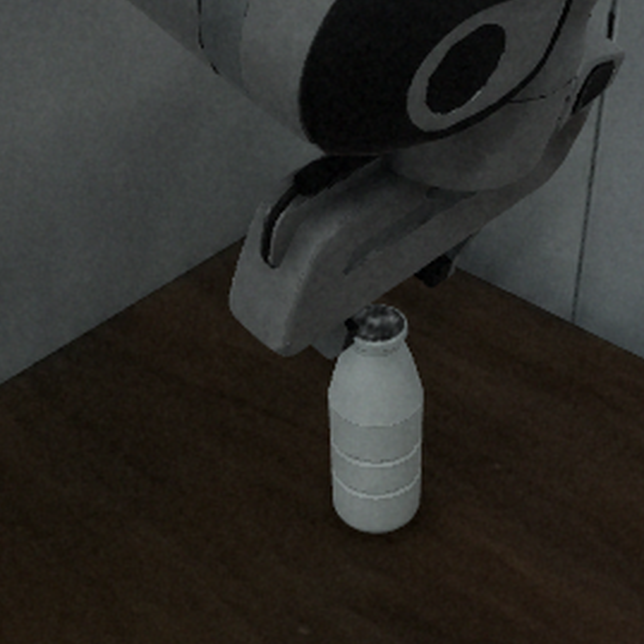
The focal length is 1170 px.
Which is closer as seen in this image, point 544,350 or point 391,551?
point 391,551

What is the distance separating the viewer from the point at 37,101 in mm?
723

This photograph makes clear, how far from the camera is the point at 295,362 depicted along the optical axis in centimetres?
78.5

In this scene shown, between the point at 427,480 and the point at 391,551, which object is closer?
the point at 391,551

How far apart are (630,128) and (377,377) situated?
317 mm

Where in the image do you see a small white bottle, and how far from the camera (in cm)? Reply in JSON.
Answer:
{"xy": [367, 480], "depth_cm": 63.3}

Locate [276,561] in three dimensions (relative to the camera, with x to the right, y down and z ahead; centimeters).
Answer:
(-2.6, 13.5, 65.3)

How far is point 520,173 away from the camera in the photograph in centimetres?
47.5

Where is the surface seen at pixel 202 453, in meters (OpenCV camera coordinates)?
(-0.074, 0.082, 0.721)

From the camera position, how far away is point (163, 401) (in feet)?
2.492

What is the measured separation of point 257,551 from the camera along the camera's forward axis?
659mm

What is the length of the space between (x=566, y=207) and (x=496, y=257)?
95mm

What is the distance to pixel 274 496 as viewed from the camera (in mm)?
691

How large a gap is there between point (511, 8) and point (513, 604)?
1.221 ft

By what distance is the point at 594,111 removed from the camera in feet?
2.670

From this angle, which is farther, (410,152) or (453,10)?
(410,152)

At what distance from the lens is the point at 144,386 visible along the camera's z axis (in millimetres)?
771

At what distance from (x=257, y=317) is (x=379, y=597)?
221 mm
